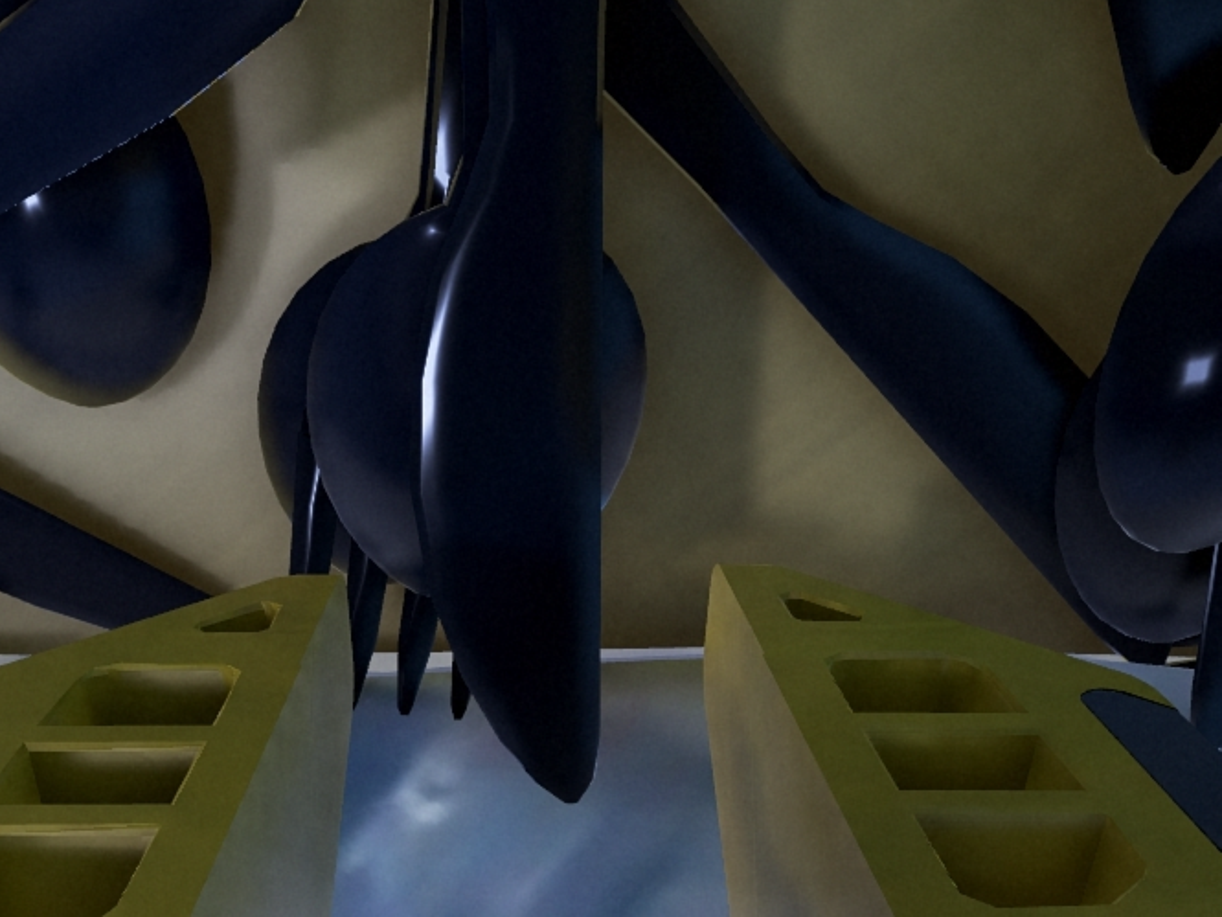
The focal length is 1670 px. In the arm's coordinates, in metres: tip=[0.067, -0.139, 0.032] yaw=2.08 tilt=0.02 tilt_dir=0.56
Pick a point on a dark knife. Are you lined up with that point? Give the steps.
Dark knife: at (2, 544)
Spot straight below the gripper: (533, 535)
Offset right in the picture ≈ -0.058 m
Offset up in the picture ≈ -0.022 m
Picture right, in the arm's axes = (cos(yaw), sin(yaw)) = (cos(2.08), sin(2.08)) = (-0.487, 0.873)
Picture up, in the arm's axes = (-sin(yaw), cos(yaw)) = (-0.873, -0.487)
Move = offset right · picture right + offset up · picture up = -0.058 · (-0.487, 0.873) + (-0.022) · (-0.873, -0.487) = (0.047, -0.040) m
New position = tip + move = (0.067, -0.139) + (0.047, -0.040) = (0.114, -0.179) m
Distance to move = √(0.047² + (-0.040)²) = 0.062 m
Lined up (within 0.02 m)? 0.062 ≥ 0.02, so no
